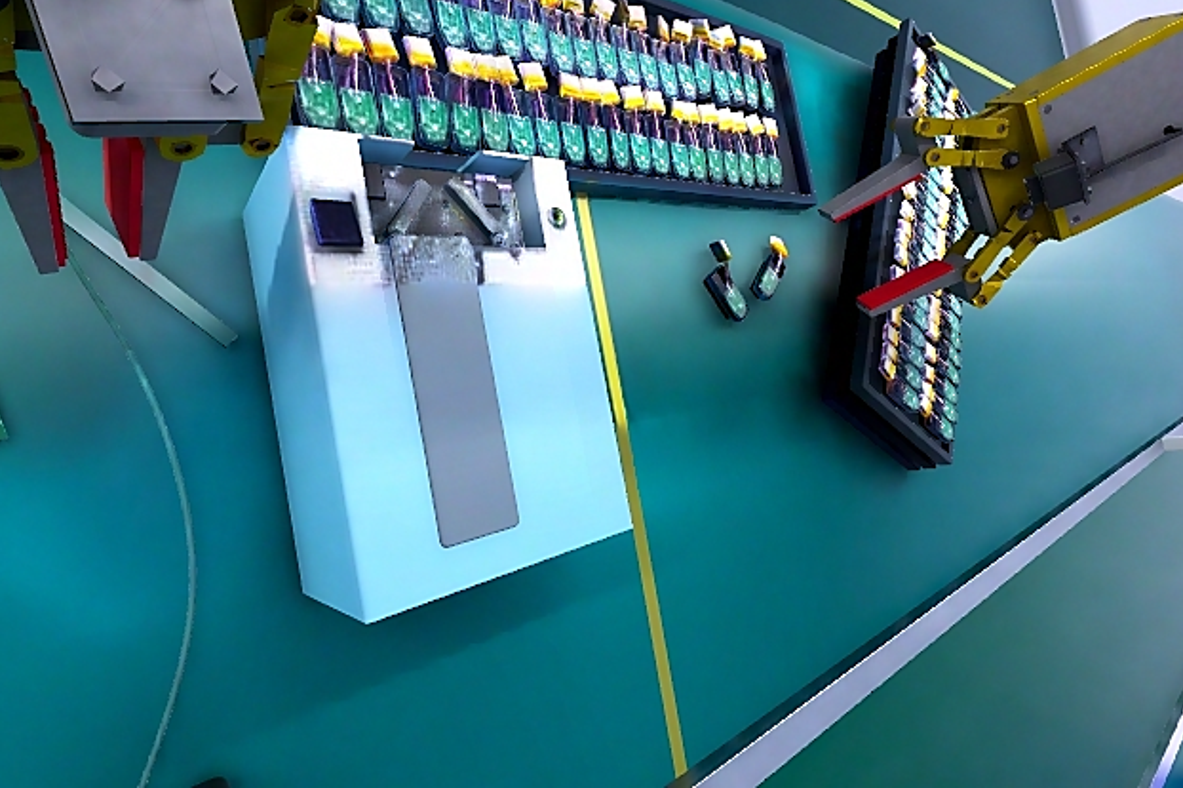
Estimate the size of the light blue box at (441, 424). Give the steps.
True size ≈ 18.6 cm
Endpoints: (388, 137), (472, 585)
Size in the image = √((472 - 388)² + (585 - 137)²) = 456 px
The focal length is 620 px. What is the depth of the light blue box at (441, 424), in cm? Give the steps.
Distance from the camera = focal length × true size / size in the image = 620 × 18.6 / 456 = 25.3 cm
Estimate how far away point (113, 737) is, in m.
0.240
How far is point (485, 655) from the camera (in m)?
0.337
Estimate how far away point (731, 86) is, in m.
0.527
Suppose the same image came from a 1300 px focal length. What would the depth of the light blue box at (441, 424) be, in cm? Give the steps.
Distance from the camera = focal length × true size / size in the image = 1300 × 18.6 / 456 = 53.0 cm
